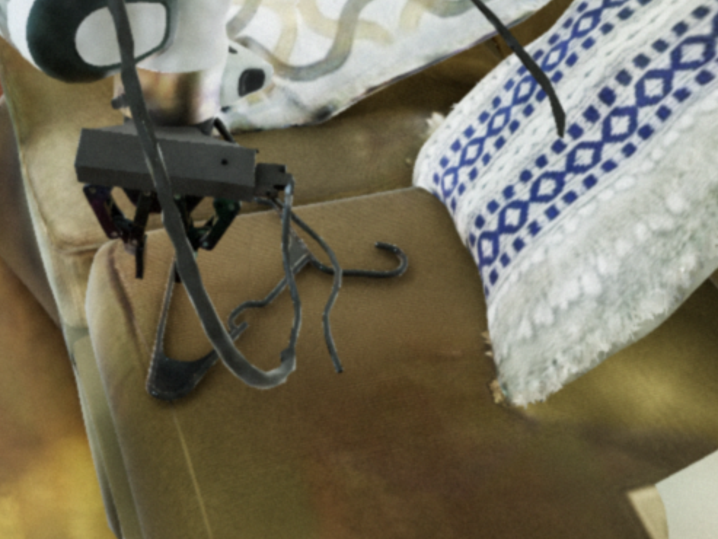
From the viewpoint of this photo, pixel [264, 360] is 34.8 in away.
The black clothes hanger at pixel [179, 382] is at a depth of 32.9 in.
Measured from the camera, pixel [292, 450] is 31.6 in away.
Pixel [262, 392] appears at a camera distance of 33.5 in.
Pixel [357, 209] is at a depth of 42.5 in.
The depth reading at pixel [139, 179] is 28.3 in.
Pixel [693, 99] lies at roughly 33.5 in from the camera.
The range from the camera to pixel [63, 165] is 42.2 in.
